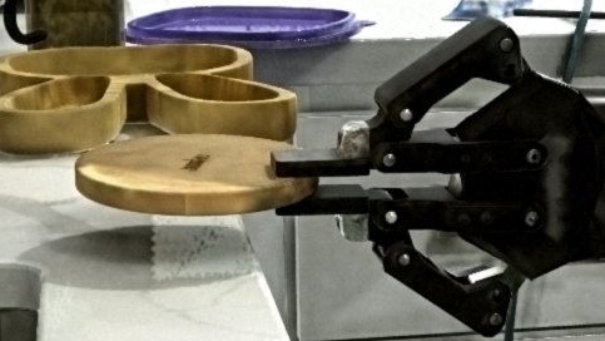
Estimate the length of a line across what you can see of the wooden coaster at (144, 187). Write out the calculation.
Actual size ≈ 7.8 cm
Edge pixels: (75, 175), (275, 175)
Size in pixels = 275 − 75 = 200 px
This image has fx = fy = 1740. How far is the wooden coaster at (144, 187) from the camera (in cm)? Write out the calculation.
Depth = focal length × actual size / size in pixels = 1740 × 7.8 / 200 = 67.9 cm
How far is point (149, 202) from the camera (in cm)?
65.7
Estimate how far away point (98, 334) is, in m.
0.587
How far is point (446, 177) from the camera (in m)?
1.387
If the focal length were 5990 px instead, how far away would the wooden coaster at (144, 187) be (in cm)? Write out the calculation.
Depth = focal length × actual size / size in pixels = 5990 × 7.8 / 200 = 233.6 cm
